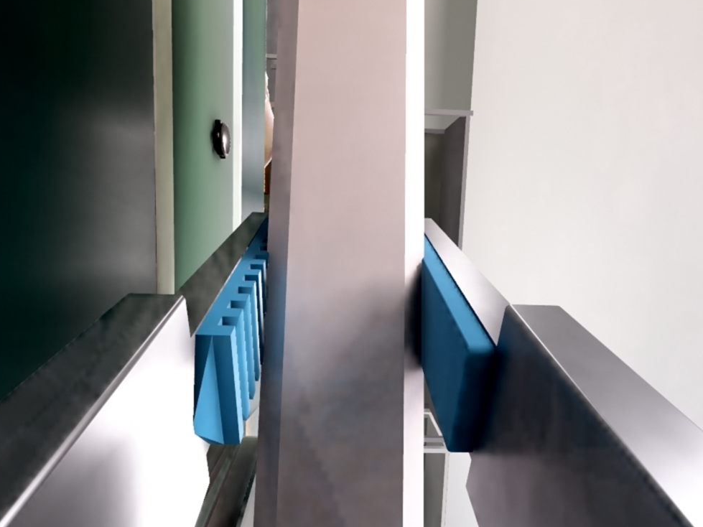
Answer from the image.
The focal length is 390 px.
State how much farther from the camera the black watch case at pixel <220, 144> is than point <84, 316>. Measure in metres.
approx. 0.273 metres

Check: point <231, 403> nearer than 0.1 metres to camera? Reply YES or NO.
YES

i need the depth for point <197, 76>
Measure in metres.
approx. 0.477 metres

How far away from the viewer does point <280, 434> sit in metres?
approx. 0.059 metres

